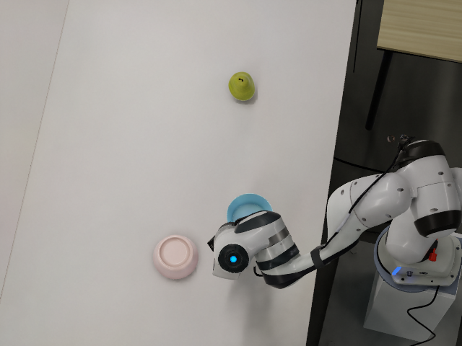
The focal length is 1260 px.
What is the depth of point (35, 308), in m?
3.25
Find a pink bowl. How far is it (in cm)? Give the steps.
Location: (172, 254)
Edges: (153, 256), (198, 256)
Size in the image = 198 - 153 = 45 px
True size ~ 11.8 cm
Depth = focal length * true size / size in the image = 1260 * 11.8 / 45 = 330.4 cm
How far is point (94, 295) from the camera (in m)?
3.26
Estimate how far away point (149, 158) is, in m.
3.38
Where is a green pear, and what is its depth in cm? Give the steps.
Location: (238, 88)
Edges: (237, 72), (245, 100)
Size in the image = sqrt((245 - 237)**2 + (100 - 72)**2) = 29 px
True size ~ 8.0 cm
Depth = focal length * true size / size in the image = 1260 * 8.0 / 29 = 347.6 cm
